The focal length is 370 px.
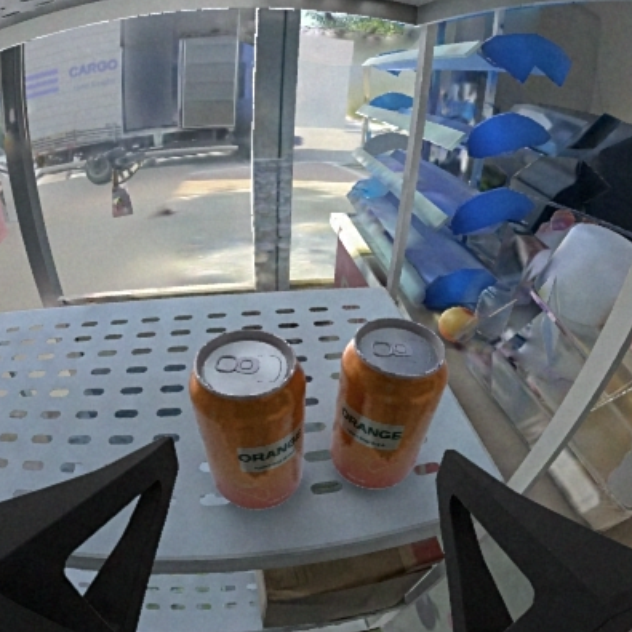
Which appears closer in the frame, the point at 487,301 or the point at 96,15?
the point at 96,15

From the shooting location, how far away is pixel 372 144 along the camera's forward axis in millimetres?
812

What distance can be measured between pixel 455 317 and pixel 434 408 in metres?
0.241

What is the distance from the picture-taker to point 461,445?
0.925ft

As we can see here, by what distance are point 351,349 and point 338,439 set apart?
0.066 metres

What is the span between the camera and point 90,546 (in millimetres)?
187

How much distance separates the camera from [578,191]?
51.0 centimetres

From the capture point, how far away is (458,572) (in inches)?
3.16

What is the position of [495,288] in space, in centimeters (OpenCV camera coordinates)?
(23.3, -3.6, 44.8)

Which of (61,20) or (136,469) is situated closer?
(136,469)

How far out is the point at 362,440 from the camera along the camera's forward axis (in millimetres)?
215

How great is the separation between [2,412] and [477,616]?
0.398 m

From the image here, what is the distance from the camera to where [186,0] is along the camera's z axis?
0.260 meters

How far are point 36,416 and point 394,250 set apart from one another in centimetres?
44.1

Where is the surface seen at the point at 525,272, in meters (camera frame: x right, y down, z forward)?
(0.303, -0.063, 0.482)

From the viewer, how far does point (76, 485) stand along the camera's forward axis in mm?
65

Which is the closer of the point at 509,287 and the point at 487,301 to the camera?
the point at 487,301
